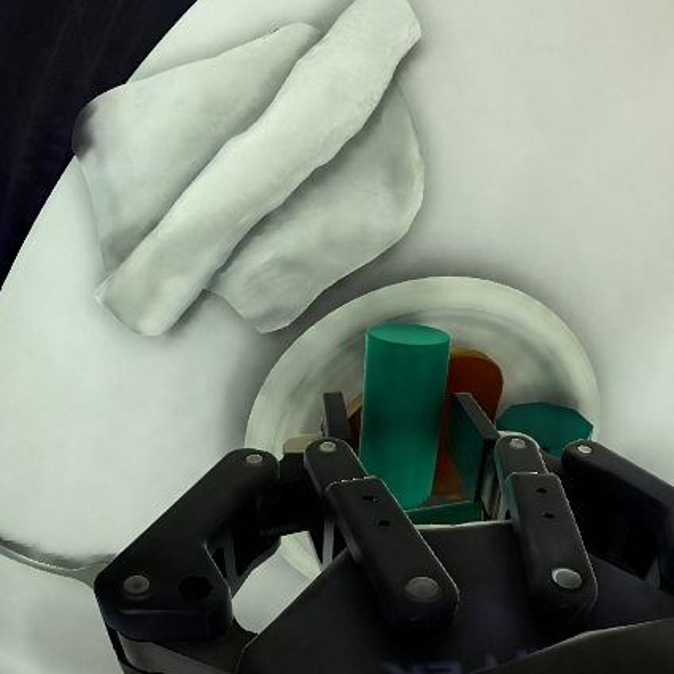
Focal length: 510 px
How far is it from the crumpled white cloth located at column 180, row 154 over to the green cylinder located at column 385, row 447? Give it in inches. roughly 4.8 in
How far away from the viewer does the crumpled white cloth located at column 180, row 154 sit? Give it in inches. The crumpled white cloth located at column 180, row 154 sits about 6.4 in away.
What's the camera's distance to the surface at column 290, row 367? Give it in inches. Close to 7.1 in.
What distance is there between the surface at column 100, row 477 and the surface at column 547, row 75? Give it in inches. Looks like 10.1 in.
Is the distance from the camera to the green cylinder located at column 385, row 447 smaller than the distance from the camera to the surface at column 539, row 487? Yes or no? no
Estimate how far from the lens the surface at column 123, row 245 is. Give it in inches. The camera is 6.9 in from the surface at column 123, row 245.
Is the surface at column 174, row 21 more than 50 in from where the picture was taken? Yes or no? no
Which is the more distant of the surface at column 228, row 530 and the surface at column 547, row 75? I'd go with the surface at column 547, row 75.
